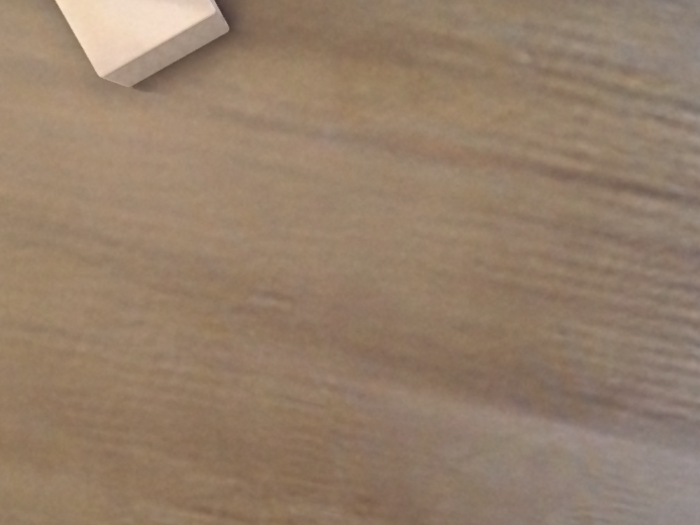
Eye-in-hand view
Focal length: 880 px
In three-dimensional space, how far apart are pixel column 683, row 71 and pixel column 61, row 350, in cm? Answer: 17.1 centimetres
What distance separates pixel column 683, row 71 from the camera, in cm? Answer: 22.1 centimetres
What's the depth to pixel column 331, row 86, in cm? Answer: 21.8 centimetres
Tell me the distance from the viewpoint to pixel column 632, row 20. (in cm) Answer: 21.9 centimetres
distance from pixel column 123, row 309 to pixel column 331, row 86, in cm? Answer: 7.7 centimetres
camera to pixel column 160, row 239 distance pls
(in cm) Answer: 22.1 centimetres
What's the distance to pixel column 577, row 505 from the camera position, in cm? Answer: 23.3 centimetres
